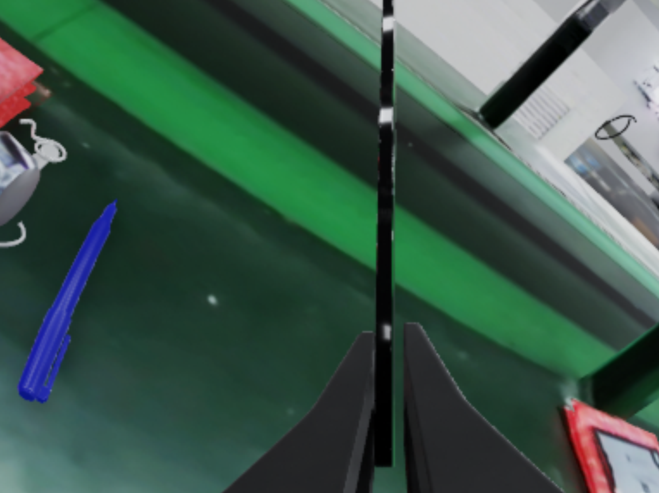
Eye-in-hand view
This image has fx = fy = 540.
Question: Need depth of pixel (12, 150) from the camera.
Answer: 226 millimeters

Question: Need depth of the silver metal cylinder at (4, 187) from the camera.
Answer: 219 millimeters

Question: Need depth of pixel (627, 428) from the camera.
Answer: 494 millimeters

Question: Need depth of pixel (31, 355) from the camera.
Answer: 210 millimeters

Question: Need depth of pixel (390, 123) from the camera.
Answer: 130 millimeters

